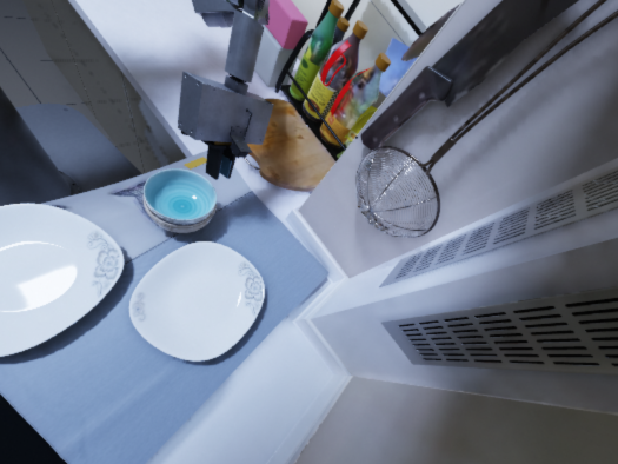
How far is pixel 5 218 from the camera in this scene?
414 mm

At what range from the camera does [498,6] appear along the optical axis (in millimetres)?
201

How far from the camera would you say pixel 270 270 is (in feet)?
1.864

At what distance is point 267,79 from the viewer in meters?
0.827

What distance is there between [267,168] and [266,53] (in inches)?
16.62

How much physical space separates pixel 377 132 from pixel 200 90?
10.25 inches

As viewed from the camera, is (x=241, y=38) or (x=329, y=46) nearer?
(x=241, y=38)

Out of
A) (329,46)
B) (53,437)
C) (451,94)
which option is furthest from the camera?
(329,46)

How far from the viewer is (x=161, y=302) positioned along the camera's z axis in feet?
1.496

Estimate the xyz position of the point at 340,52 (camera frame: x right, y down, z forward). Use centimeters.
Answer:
(9.8, -50.6, 64.6)

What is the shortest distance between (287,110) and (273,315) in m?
0.668

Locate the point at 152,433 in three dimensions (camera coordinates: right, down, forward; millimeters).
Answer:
(-238, 316, 388)

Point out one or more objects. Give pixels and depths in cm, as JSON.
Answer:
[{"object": "hanging wire strainer", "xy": [433, 158], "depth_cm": 27.4}, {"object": "white floral plate", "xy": [21, 250], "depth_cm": 41.8}, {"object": "teal bowl", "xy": [179, 204], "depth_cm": 52.1}, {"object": "green bottle", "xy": [307, 72], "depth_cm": 75.3}, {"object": "cooking oil bottle", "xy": [366, 81], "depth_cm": 63.1}]

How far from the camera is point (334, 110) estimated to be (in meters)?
0.719

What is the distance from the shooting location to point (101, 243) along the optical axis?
1.467 ft

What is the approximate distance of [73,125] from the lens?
0.933 metres

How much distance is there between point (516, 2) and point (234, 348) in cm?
62.2

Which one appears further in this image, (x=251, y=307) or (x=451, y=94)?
(x=251, y=307)
